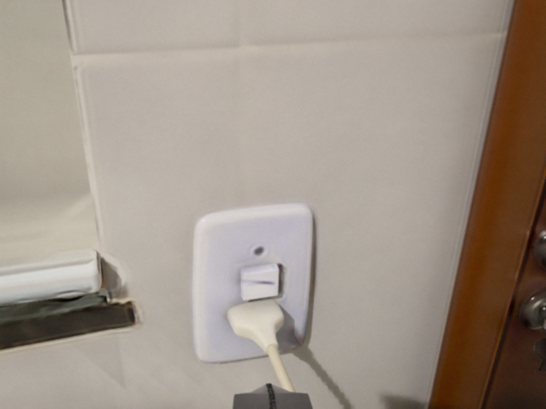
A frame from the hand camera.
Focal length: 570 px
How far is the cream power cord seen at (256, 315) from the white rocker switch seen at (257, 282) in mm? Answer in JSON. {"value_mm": 22}
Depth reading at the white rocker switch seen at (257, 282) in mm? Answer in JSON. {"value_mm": 367}
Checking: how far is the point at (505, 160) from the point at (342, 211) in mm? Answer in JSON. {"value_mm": 117}
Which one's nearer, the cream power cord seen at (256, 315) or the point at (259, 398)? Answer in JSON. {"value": "point at (259, 398)"}
